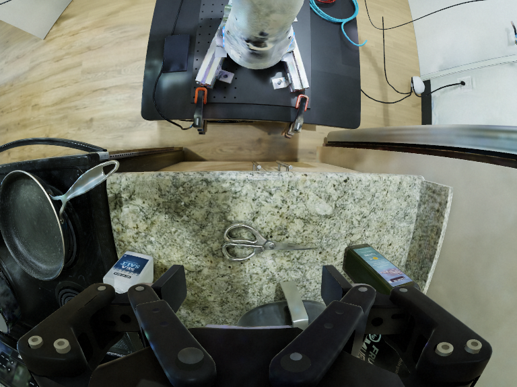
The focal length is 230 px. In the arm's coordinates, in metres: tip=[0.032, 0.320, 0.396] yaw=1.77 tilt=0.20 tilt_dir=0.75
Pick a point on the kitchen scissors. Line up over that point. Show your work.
Kitchen scissors: at (243, 243)
Going straight down, the gripper lands at: (239, 184)
Error right in the image ≈ 0.006 m
Error up in the image ≈ -0.129 m
Image right, in the arm's axes = (cos(yaw), sin(yaw)) = (cos(1.77), sin(1.77)) = (-0.198, 0.980)
Image up, in the arm's axes = (-sin(yaw), cos(yaw)) = (-0.980, -0.198)
Move = error right × image right + error up × image up = 0.006 × (-0.198, 0.980) + (-0.129) × (-0.980, -0.198) = (0.125, 0.031) m
Target = tip + move = (0.032, 0.320) + (0.125, 0.031) = (0.157, 0.351) m
Length of the move = √(0.125² + 0.031²) = 0.129 m
Lined up before the move (within 0.02 m)? 0.129 ≥ 0.02, so no
